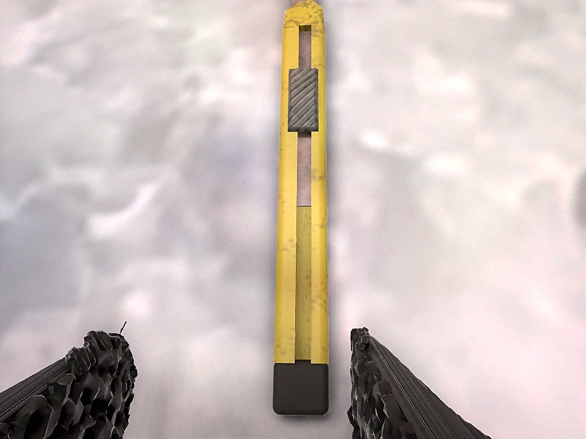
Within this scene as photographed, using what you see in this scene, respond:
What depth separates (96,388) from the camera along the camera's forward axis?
3.08 inches

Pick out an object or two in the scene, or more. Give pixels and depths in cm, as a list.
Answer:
- yellow utility knife (308, 364): 11.0 cm

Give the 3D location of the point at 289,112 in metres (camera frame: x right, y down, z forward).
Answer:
(-0.001, -0.031, 0.131)

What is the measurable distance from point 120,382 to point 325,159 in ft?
0.253

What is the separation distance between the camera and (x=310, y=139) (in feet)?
0.434

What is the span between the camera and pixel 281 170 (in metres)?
0.127

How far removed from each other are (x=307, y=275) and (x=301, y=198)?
22 mm

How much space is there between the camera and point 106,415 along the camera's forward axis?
8.5 centimetres

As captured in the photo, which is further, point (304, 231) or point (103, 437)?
point (304, 231)

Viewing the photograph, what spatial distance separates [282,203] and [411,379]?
0.066 m

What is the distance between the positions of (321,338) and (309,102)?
66mm

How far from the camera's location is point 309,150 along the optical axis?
131mm

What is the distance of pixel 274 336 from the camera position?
0.114 meters

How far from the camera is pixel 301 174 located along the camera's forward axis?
0.129m

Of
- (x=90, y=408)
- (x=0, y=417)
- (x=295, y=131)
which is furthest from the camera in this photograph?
(x=295, y=131)

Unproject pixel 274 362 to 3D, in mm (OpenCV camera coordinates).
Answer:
(-4, 35, 111)

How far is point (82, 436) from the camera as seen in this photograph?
0.241ft
